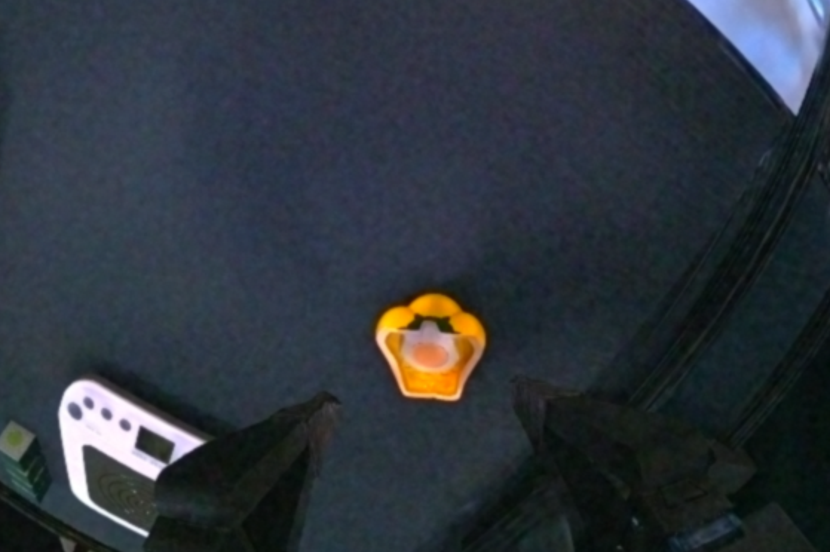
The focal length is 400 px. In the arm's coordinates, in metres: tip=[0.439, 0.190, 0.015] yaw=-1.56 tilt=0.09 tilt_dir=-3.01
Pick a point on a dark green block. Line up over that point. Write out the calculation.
Dark green block: pixel (14, 435)
Spot straight below the gripper: (420, 343)
Gap right in the picture: about -0.397 m
Gap up in the picture: about -0.112 m
Picture right, in the arm's axes = (cos(yaw), sin(yaw)) = (cos(-1.56), sin(-1.56)) = (0.011, -1.000)
Picture up, in the arm's axes = (-sin(yaw), cos(yaw)) = (1.000, 0.011)
Move = gap right * picture right + gap up * picture up = -0.397 * (0.011, -1.000) + (-0.112) * (1.000, 0.011) = (-0.116, 0.396) m
Goal = tip + move = (0.439, 0.190) + (-0.116, 0.396) = (0.323, 0.586) m
Distance to move = sqrt((-0.116)^2 + 0.396^2) = 0.413 m
Lined up already (within 0.02 m)? 0.413 >= 0.02, so no
